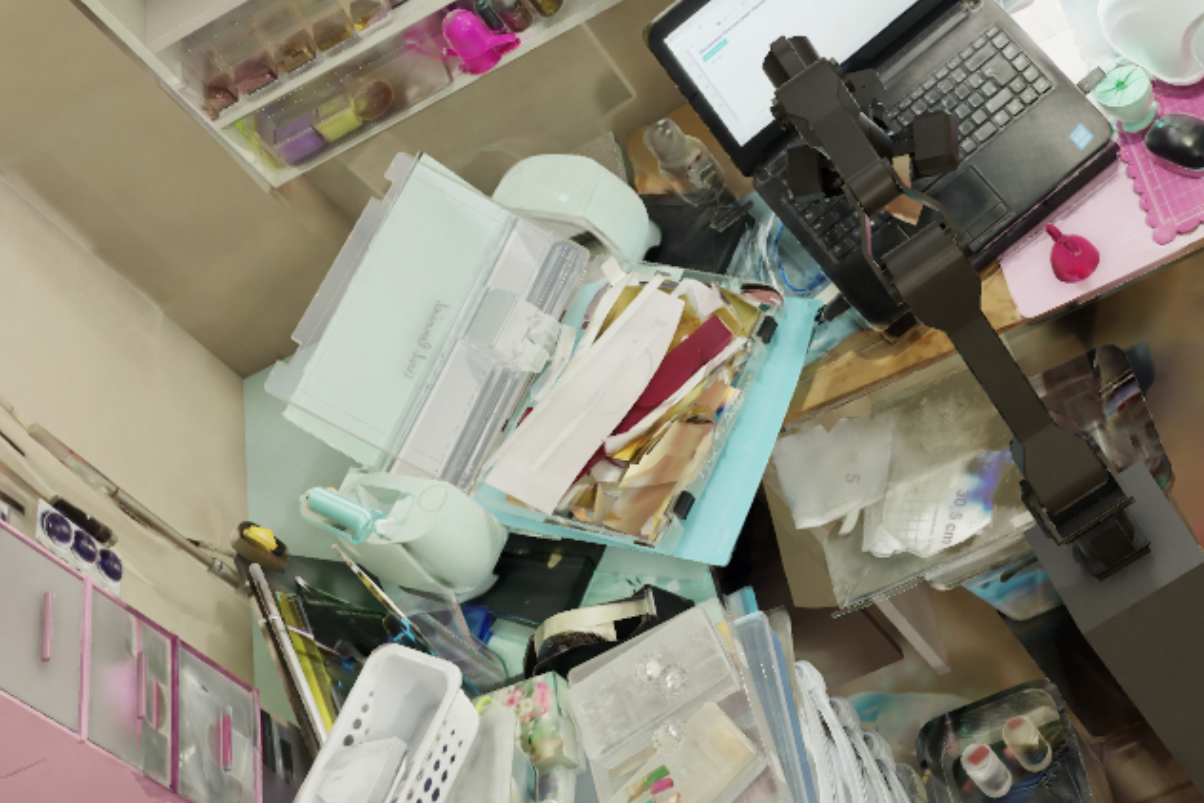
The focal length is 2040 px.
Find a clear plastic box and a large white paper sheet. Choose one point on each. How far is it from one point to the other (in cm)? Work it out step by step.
Clear plastic box: at (432, 351), depth ≈ 235.3 cm
Large white paper sheet: at (588, 377), depth ≈ 232.4 cm
Difference in the image plane ≈ 18.4 cm
Depth difference = 235.3 - 232.4 = 2.9 cm
Total distance = √(difference in the image plane² + depth difference²) = √(18.4² + 2.9²) = 18.6 cm
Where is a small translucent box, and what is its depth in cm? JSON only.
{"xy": [714, 771], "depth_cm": 193.7}
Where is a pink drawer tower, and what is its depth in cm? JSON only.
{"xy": [88, 687], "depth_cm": 188.6}
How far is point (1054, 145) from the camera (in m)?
2.25
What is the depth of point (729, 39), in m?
2.23
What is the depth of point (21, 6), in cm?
225.9
